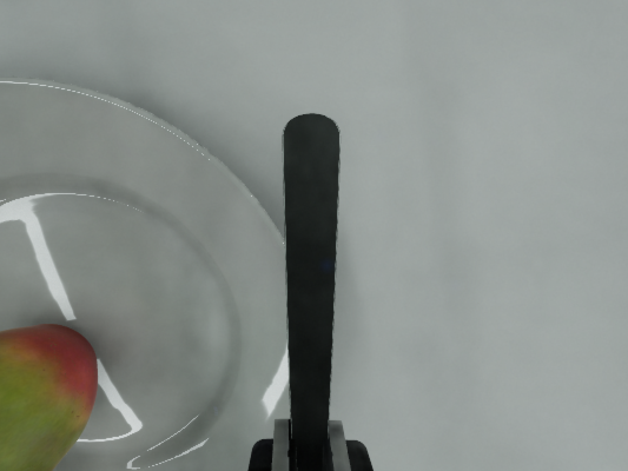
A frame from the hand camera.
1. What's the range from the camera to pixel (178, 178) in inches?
5.0 inches
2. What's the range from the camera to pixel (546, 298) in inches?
7.4 inches
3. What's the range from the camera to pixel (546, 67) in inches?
6.3 inches
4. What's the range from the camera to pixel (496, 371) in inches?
7.7 inches
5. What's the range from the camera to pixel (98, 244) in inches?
5.7 inches
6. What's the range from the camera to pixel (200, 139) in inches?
5.9 inches
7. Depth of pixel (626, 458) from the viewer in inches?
8.7 inches
